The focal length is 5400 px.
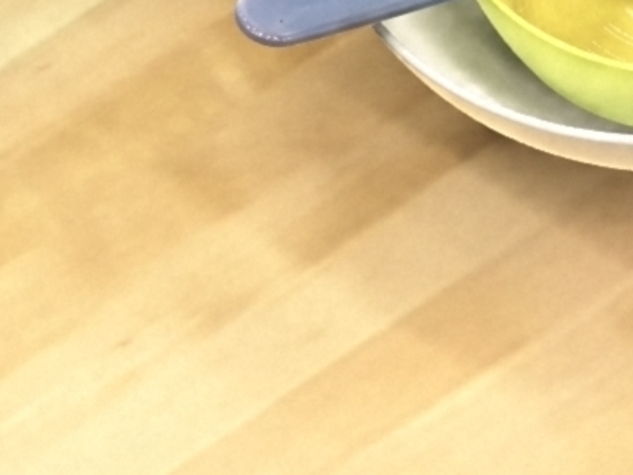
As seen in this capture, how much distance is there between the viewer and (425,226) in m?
1.321

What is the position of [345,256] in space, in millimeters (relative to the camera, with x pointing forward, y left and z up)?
(1319, -7, -5)

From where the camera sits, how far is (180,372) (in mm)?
1305

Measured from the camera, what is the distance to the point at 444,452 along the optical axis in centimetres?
128.0

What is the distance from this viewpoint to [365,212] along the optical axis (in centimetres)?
132.6

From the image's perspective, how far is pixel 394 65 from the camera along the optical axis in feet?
4.439

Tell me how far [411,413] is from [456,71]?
8.2 centimetres

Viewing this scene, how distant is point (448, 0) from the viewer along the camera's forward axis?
1259mm

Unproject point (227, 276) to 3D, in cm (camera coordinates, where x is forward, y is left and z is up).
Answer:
(132.0, 2.2, -1.0)

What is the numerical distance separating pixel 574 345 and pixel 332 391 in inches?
2.31

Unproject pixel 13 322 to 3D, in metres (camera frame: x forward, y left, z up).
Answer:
(1.321, 0.074, -0.021)

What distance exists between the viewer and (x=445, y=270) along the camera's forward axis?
1312mm

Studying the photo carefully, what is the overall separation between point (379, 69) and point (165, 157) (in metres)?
0.058

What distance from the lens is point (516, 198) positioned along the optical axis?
132.3 cm

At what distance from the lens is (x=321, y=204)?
1330mm
